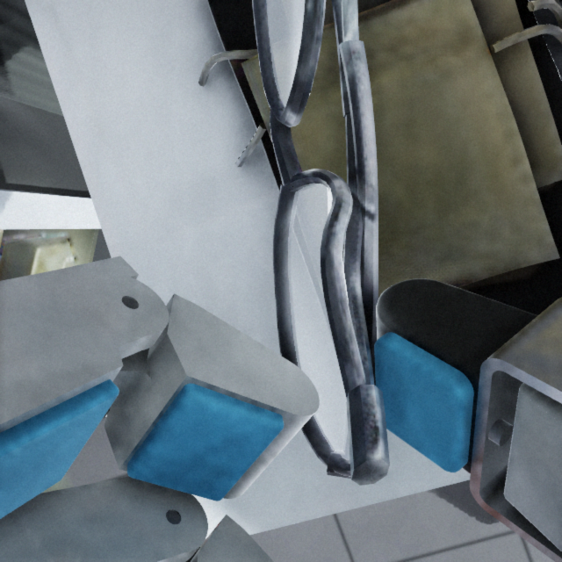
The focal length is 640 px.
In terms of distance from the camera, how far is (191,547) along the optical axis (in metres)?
0.112

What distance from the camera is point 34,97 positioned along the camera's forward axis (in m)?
1.007

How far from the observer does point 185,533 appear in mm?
113

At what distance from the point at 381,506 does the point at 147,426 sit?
111.3 centimetres

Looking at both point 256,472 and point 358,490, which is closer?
point 256,472

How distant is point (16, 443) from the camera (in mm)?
75

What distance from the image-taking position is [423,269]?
0.187m

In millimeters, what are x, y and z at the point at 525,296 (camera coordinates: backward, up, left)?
(-191, -5, -73)

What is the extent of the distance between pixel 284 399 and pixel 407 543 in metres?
1.136

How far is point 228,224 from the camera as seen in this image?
8.36 inches

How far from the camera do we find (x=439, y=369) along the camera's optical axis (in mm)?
98

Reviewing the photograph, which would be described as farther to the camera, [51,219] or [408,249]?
[51,219]

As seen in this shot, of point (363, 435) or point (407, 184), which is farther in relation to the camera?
point (407, 184)

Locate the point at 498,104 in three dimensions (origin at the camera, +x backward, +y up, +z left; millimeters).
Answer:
(-177, 49, -60)

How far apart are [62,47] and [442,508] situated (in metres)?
1.074

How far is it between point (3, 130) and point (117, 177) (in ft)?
2.345

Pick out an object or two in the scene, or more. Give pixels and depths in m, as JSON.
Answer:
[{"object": "black eyeglasses", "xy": [304, 270], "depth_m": 0.131}]

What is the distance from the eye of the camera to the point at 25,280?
93 mm
